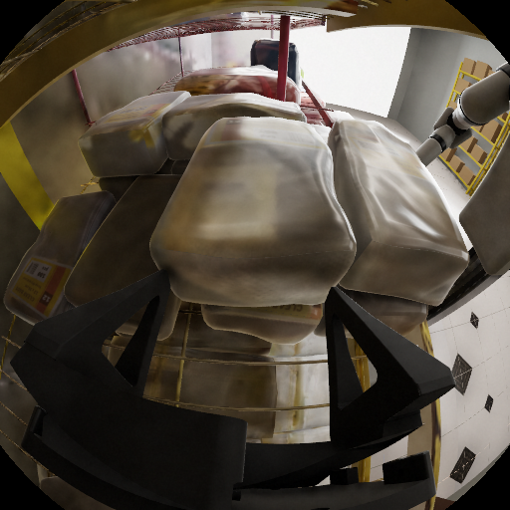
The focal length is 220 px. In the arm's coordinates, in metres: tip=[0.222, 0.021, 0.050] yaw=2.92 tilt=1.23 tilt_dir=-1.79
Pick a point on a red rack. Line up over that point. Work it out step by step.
Red rack: pixel (285, 32)
Going straight down, the gripper lands at: (247, 329)
Offset right in the image ≈ 0.020 m
Offset up in the image ≈ 0.402 m
Image right, in the arm's axes = (cos(yaw), sin(yaw)) = (cos(2.92), sin(2.92)) = (-0.976, 0.220)
Image up, in the arm's axes = (-sin(yaw), cos(yaw)) = (-0.220, -0.976)
Move = offset right × image right + offset up × image up = 0.020 × (-0.976, 0.220) + 0.402 × (-0.220, -0.976) = (-0.108, -0.388) m
Target = tip + move = (0.222, 0.021) + (-0.108, -0.388) = (0.114, -0.367) m
Distance to move = √((-0.108)² + (-0.388)²) = 0.403 m
Lined up already (within 0.02 m)? 0.403 ≥ 0.02, so no
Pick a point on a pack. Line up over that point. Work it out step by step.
Pack: pixel (123, 149)
Going straight down, the gripper lands at: (247, 329)
Offset right in the image ≈ -0.166 m
Offset up in the image ≈ 0.157 m
Image right, in the arm's axes = (cos(yaw), sin(yaw)) = (cos(2.92), sin(2.92)) = (-0.976, 0.220)
Image up, in the arm's axes = (-sin(yaw), cos(yaw)) = (-0.220, -0.976)
Move = offset right × image right + offset up × image up = -0.166 × (-0.976, 0.220) + 0.157 × (-0.220, -0.976) = (0.127, -0.190) m
Target = tip + move = (0.222, 0.021) + (0.127, -0.190) = (0.349, -0.169) m
Distance to move = √(0.127² + (-0.190)²) = 0.229 m
Lined up already (within 0.02 m)? 0.229 ≥ 0.02, so no
